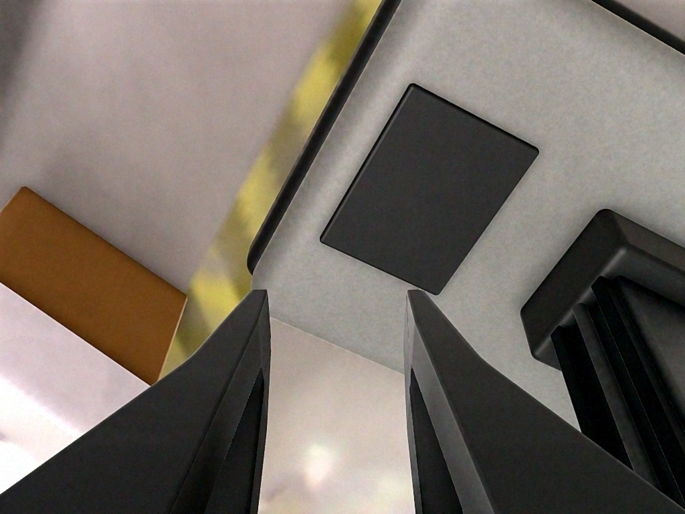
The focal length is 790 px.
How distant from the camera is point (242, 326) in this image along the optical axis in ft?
0.41

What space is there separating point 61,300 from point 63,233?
4.83 inches

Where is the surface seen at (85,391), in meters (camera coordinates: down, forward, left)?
(0.143, 0.839, 0.272)

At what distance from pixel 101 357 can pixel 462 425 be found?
0.85m

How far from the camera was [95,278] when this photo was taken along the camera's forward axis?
1025 mm

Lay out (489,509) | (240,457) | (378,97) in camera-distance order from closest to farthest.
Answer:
(489,509), (240,457), (378,97)

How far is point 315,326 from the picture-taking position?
0.92 m

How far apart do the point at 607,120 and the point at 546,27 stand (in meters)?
0.12

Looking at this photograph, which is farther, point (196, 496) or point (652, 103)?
point (652, 103)

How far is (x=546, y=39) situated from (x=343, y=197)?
251 mm

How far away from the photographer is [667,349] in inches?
26.74

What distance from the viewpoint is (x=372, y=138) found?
2.610 ft

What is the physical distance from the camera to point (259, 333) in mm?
130

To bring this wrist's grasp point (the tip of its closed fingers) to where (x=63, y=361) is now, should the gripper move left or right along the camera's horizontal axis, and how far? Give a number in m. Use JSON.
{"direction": "left", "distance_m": 0.296}

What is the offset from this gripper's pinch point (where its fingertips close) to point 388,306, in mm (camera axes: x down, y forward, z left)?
(46, 750, -54)

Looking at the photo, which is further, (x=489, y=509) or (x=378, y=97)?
(x=378, y=97)

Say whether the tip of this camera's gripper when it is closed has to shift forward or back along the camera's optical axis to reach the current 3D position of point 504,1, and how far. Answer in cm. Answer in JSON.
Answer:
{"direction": "forward", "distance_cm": 57.3}

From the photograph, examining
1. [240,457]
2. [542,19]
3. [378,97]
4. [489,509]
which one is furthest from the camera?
[378,97]

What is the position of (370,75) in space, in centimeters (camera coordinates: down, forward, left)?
(-17.9, 78.4, -2.7)

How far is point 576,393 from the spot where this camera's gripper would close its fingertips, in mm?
619

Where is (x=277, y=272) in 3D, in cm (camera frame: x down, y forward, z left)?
(1.8, 88.7, 7.2)

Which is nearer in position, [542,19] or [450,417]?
[450,417]

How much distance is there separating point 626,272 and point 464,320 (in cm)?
20.3

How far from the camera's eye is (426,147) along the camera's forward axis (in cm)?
79.0

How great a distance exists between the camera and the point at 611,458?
3.38 inches

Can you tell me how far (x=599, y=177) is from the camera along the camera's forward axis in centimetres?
80.9

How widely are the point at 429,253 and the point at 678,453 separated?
351mm
